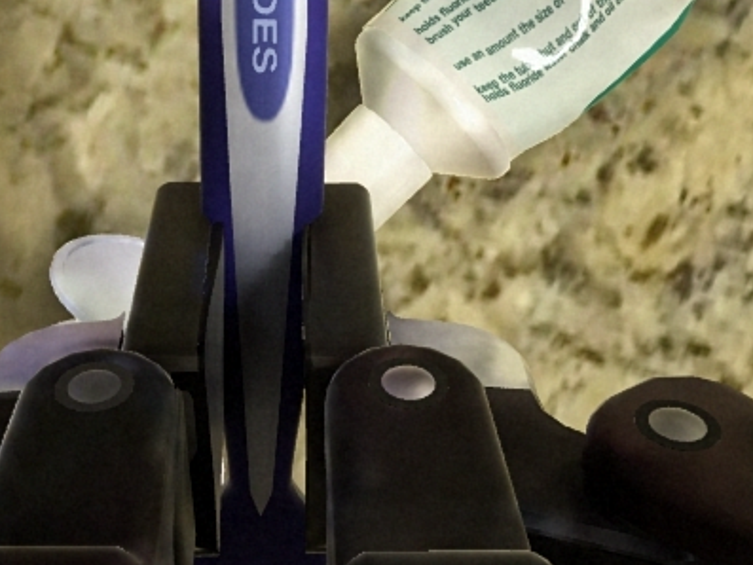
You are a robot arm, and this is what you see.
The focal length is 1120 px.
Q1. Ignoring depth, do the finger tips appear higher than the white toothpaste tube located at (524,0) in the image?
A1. no

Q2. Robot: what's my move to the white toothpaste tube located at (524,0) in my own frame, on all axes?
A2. 4.2 centimeters right / 1.1 centimeters up / 6.9 centimeters forward

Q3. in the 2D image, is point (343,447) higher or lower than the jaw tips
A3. lower

